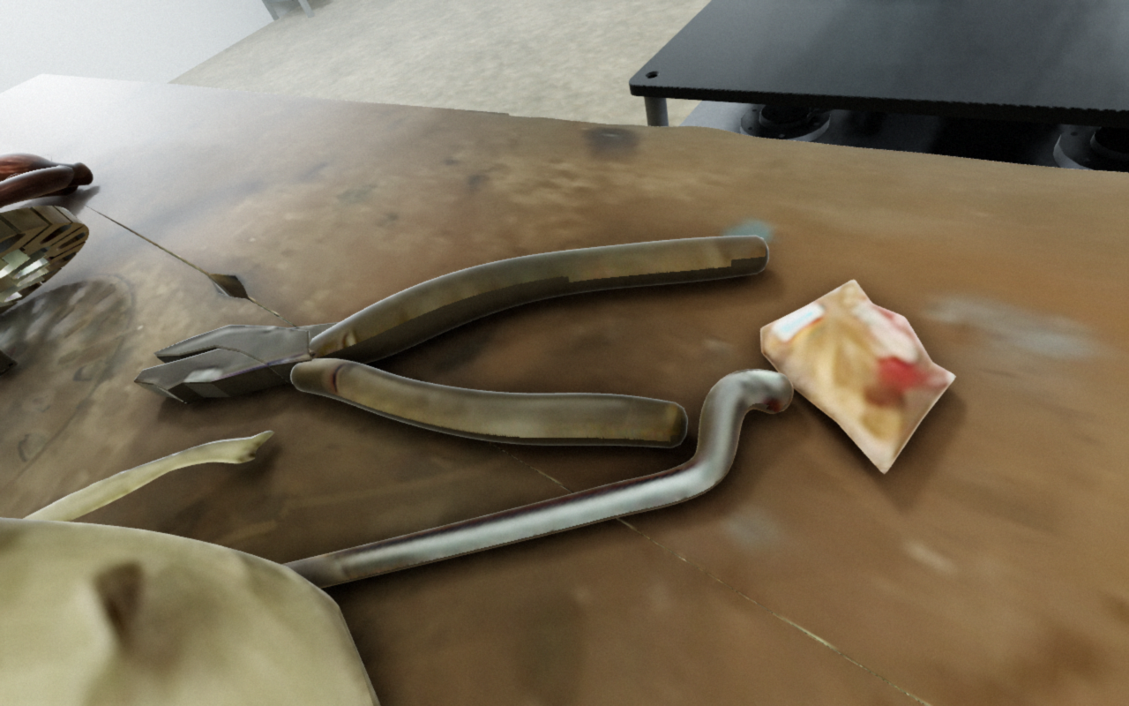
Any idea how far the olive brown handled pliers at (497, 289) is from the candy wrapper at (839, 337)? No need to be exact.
10 cm
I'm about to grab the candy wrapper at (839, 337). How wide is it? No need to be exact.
4 cm
